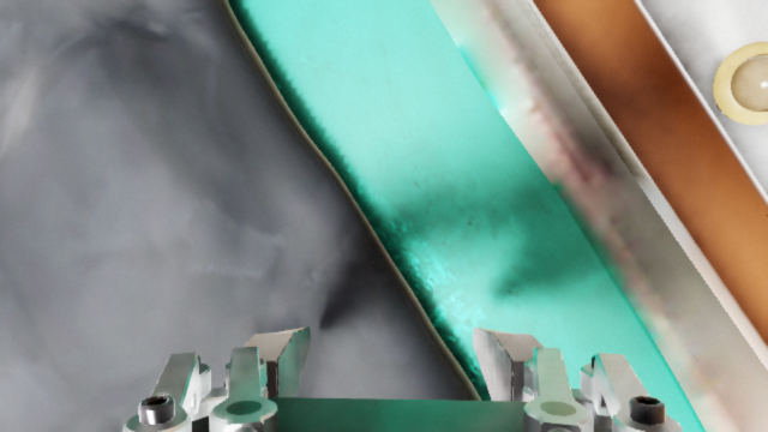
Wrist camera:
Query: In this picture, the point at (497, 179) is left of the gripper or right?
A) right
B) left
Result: A)
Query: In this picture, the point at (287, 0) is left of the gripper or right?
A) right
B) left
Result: B)
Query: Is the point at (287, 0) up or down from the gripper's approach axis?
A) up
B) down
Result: A)
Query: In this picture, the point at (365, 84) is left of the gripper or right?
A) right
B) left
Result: B)
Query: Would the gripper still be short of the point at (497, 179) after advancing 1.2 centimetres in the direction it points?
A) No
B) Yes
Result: B)
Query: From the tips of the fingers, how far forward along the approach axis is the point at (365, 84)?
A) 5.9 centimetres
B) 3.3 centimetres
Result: B)
